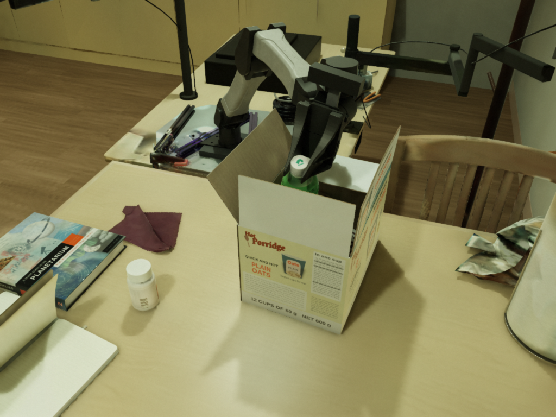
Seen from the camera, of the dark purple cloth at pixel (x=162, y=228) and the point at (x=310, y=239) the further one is the dark purple cloth at pixel (x=162, y=228).
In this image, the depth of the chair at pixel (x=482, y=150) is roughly 1251 millimetres.
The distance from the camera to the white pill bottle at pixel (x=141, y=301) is 902 millimetres.
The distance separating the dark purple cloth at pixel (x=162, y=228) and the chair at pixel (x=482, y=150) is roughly 820 millimetres.
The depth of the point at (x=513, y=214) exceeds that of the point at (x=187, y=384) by 496 millimetres.
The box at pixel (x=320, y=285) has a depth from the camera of 831 millimetres.
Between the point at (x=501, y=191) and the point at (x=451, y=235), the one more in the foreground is the point at (x=451, y=235).
